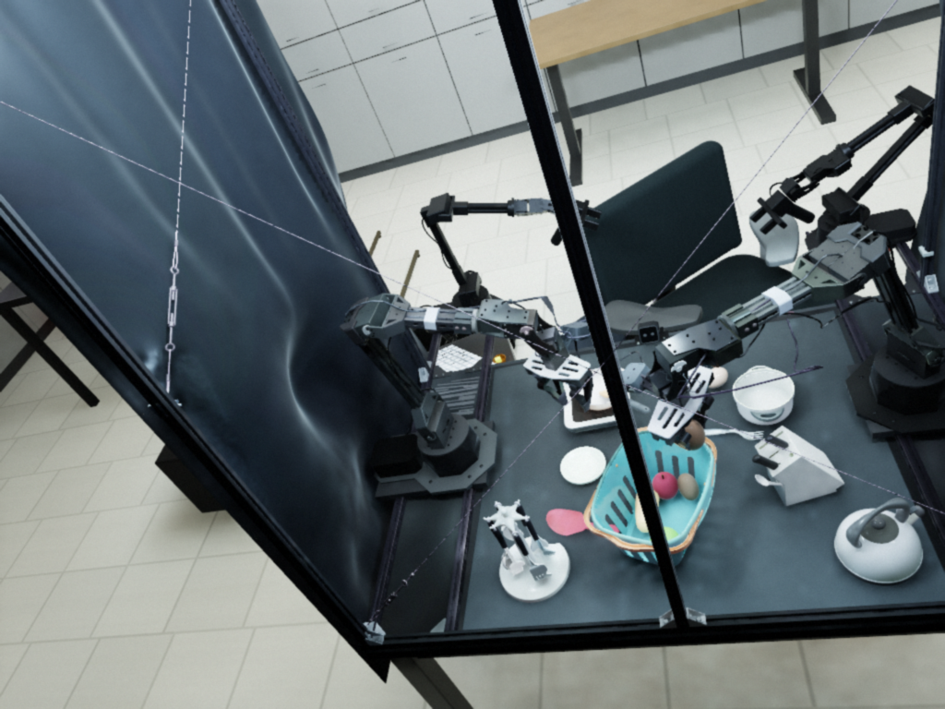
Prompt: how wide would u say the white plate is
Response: Width-wise, the white plate comes in at 0.10 metres.

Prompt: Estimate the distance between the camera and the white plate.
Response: Relative to the camera, the white plate sits at a depth of 1.52 metres.

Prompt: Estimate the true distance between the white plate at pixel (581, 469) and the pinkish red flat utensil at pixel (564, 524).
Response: The distance from the white plate at pixel (581, 469) to the pinkish red flat utensil at pixel (564, 524) is 0.14 metres.

